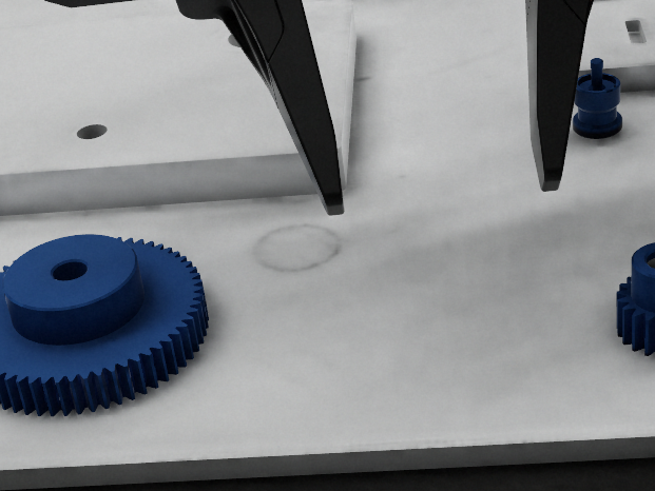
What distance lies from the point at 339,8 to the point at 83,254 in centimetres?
16.4

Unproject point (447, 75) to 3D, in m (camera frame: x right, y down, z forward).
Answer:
(0.039, -0.055, 0.470)

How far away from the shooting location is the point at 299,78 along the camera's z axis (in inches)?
12.82

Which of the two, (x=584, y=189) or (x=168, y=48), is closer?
(x=584, y=189)

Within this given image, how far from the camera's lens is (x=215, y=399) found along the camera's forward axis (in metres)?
0.341

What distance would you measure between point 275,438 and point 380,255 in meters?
0.075

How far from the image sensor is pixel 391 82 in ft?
1.540

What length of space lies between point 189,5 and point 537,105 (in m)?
0.096

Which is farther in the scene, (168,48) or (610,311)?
(168,48)

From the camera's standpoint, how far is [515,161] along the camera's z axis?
419 millimetres

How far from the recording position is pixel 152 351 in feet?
1.131

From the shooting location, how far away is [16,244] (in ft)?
1.344

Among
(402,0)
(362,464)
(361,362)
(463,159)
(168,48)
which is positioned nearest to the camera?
(362,464)

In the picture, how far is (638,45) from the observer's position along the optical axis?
0.453 m

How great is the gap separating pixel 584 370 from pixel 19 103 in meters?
0.208

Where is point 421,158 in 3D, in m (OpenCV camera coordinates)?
(0.027, -0.025, 0.426)

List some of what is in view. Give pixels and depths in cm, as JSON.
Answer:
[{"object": "small blue cylinder", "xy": [599, 112], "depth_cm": 42.0}, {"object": "large blue gear", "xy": [110, 305], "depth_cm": 34.7}]

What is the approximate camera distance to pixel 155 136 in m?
0.426
